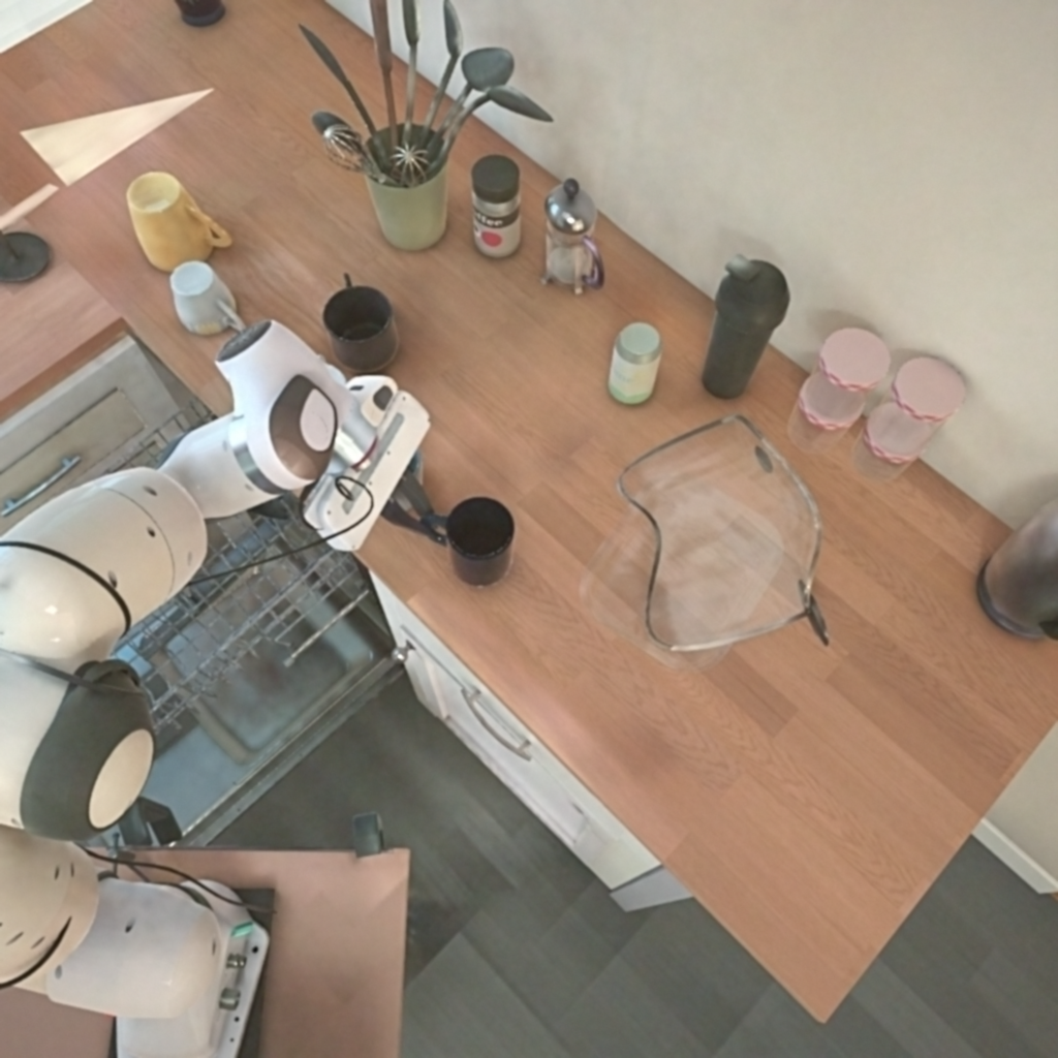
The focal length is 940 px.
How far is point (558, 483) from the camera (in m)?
1.296
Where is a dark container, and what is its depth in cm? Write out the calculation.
Location: (743, 299)
Edge pixels: (714, 320), (769, 338)
Apparent size = √((769 − 714)² + (338 − 320)²) = 58 px
Real size ≈ 7.5 cm
Depth = focal length × real size ÷ apparent size = 940 × 7.5 ÷ 58 = 121.6 cm
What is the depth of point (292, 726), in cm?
179.6
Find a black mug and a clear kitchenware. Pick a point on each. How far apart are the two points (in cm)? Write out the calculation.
Black mug: pixel (353, 317), depth ≈ 137.7 cm
Clear kitchenware: pixel (739, 486), depth ≈ 121.5 cm
Gap across the image ≈ 58.9 cm
Depth gap = 137.7 − 121.5 = 16.2 cm
Straight-line distance = √(gap across the image² + depth gap²) = √(58.9² + 16.2²) = 61.1 cm
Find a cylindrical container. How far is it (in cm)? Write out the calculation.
Location: (633, 345)
Edge pixels: (612, 359), (658, 366)
Apparent size = √((658 − 612)² + (366 − 359)²) = 47 px
Real size ≈ 6.2 cm
Depth = focal length × real size ÷ apparent size = 940 × 6.2 ÷ 47 = 124.0 cm
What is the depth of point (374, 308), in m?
1.358
